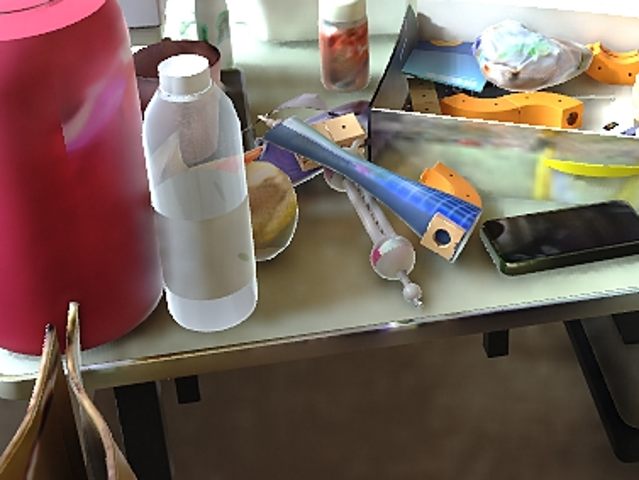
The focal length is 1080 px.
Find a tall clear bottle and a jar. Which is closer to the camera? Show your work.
Tall clear bottle: pixel (195, 211), depth: about 93.4 cm
Jar: pixel (338, 39), depth: about 138.2 cm
Compare the depths: 93.4 < 138.2
Closer to the camera: tall clear bottle
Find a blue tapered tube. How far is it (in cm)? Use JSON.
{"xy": [453, 214], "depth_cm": 105.5}
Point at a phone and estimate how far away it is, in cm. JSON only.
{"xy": [575, 234], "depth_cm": 109.5}
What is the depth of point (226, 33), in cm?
145.5
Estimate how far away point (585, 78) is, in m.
1.43
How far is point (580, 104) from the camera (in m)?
1.30
